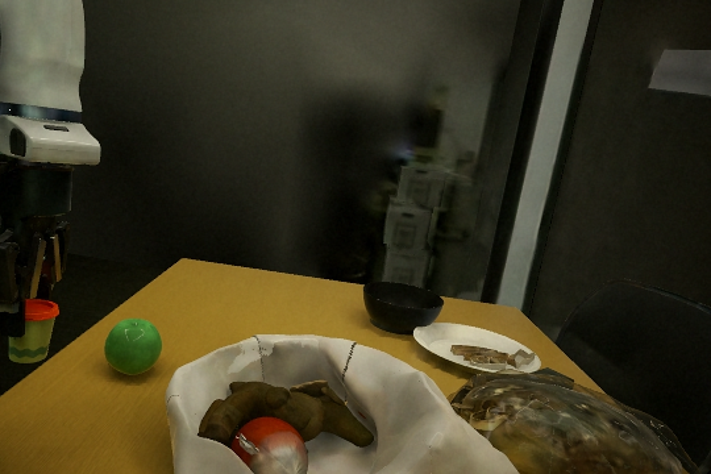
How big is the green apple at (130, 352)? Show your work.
Physical size: about 8.1 cm
Edges: (121, 371), (146, 320)
Apparent size = sqrt((146 - 121)^2 + (371 - 320)^2) = 57 px
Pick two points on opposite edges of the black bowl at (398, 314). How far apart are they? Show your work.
Physical size: about 14.9 cm
Edges: (364, 302), (438, 315)
Apparent size = sqrt((438 - 364)^2 + (315 - 302)^2) = 75 px
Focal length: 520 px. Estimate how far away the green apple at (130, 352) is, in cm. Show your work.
Distance = focal length * physical size / apparent size = 520 * 8.1 / 57 = 73.9 cm
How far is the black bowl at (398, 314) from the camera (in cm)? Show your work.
Distance = focal length * physical size / apparent size = 520 * 14.9 / 75 = 103.3 cm
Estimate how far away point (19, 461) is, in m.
0.557
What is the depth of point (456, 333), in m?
1.090
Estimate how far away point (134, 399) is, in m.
0.706
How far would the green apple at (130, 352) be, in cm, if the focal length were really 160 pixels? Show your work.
Distance = focal length * physical size / apparent size = 160 * 8.1 / 57 = 22.7 cm
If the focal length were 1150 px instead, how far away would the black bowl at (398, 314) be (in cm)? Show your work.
Distance = focal length * physical size / apparent size = 1150 * 14.9 / 75 = 228.5 cm
